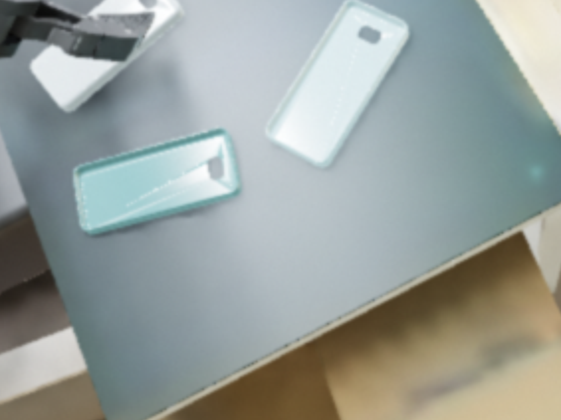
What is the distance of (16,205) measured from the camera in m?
1.38

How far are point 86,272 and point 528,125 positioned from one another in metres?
0.37

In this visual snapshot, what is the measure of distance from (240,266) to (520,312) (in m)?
0.24

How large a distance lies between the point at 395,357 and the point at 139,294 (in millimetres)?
226

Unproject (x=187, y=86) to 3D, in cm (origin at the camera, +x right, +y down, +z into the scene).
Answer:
(-8.0, -10.6, 88.3)

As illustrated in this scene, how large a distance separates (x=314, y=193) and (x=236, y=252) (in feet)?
0.26

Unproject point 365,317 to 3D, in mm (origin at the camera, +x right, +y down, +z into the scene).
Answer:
(72, 93, 918)

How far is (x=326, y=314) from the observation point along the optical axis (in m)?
0.81

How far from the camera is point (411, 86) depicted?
2.773 ft

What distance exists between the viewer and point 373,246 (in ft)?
2.68

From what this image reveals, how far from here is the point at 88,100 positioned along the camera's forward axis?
0.90m

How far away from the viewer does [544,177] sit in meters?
0.81

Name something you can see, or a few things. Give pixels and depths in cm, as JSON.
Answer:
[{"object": "teal phone case", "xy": [171, 191], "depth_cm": 85.9}]

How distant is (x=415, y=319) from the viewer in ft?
2.98

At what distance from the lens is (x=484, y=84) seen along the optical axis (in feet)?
2.74
